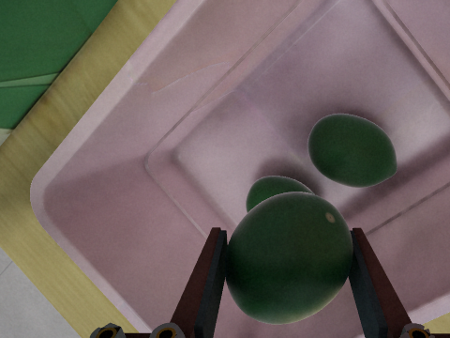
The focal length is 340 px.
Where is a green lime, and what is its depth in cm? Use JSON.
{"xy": [293, 241], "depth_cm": 13.6}
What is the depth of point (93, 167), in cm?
25.0
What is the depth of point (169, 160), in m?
0.345
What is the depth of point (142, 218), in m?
0.285
